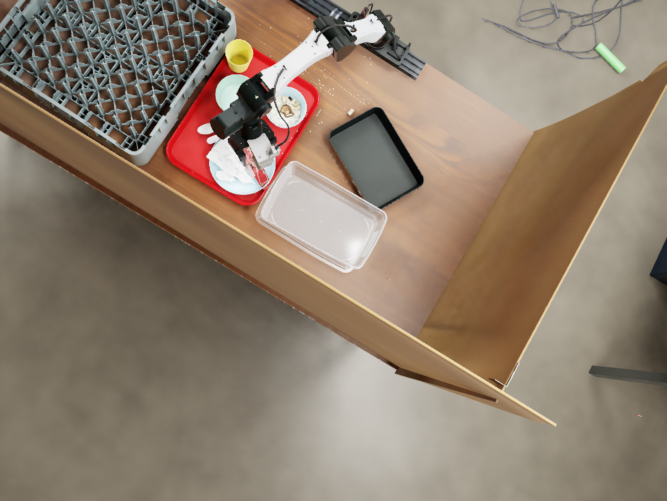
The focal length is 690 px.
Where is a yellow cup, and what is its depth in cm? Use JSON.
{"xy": [240, 49], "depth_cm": 196.0}
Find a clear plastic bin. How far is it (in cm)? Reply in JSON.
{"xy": [324, 221], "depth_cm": 196.8}
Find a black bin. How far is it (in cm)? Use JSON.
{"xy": [382, 160], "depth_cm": 202.0}
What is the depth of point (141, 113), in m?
1.853
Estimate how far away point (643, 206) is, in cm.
297.1
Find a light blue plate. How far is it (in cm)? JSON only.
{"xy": [232, 185], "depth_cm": 194.2}
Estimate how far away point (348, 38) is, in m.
1.684
